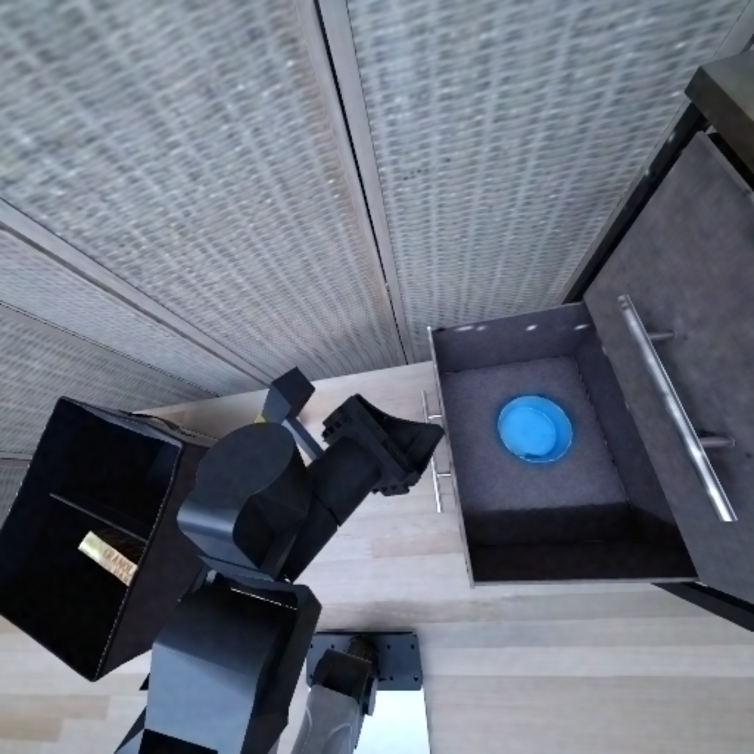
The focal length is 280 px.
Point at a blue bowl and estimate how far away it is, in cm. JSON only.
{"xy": [535, 433], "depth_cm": 52.5}
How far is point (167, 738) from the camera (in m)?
0.150
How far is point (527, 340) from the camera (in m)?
0.496
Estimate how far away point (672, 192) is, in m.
0.235
